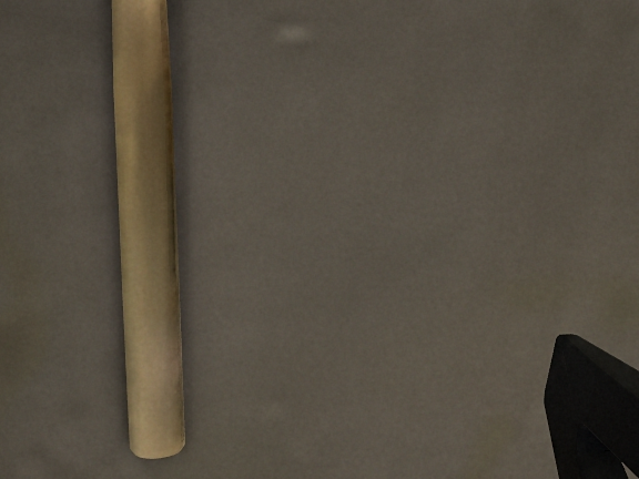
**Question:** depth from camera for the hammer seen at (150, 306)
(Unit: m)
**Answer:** Estimated at 0.378m.

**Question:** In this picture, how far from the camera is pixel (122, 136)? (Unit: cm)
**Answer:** About 35.8cm.

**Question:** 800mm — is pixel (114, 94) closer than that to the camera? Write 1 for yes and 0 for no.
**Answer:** 1

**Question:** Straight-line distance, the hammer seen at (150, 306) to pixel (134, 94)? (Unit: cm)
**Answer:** approx 9.6cm

